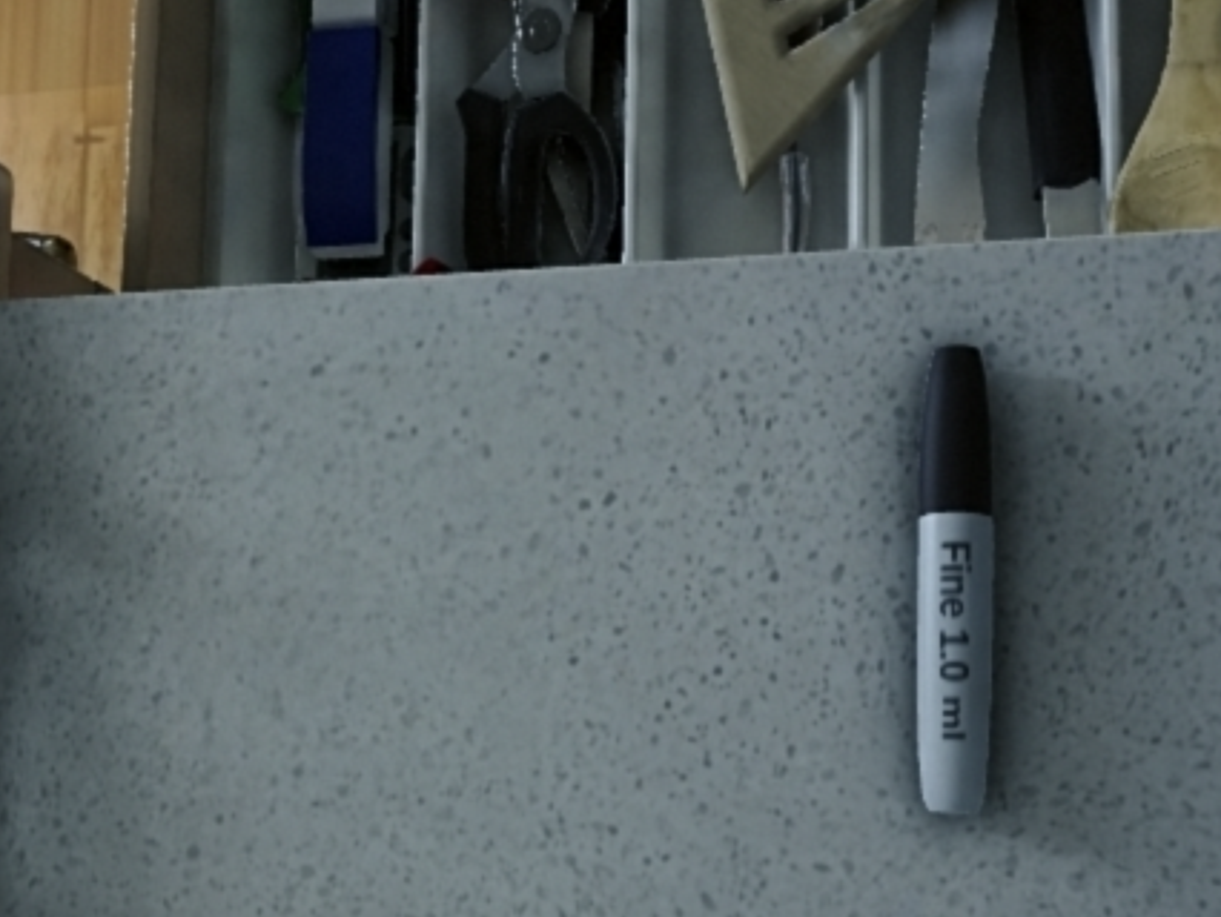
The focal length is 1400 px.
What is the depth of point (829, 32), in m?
0.56
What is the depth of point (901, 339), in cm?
43.6
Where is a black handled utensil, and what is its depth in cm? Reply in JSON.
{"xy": [1047, 24], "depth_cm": 56.4}
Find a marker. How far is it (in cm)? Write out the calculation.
Pixel: (950, 408)
Edges: (955, 343), (955, 813)
Size in pixels = 813 - 343 = 470 px
Physical size ~ 13.8 cm
Depth = focal length * physical size / size in pixels = 1400 * 13.8 / 470 = 41.1 cm
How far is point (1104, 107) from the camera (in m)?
0.54
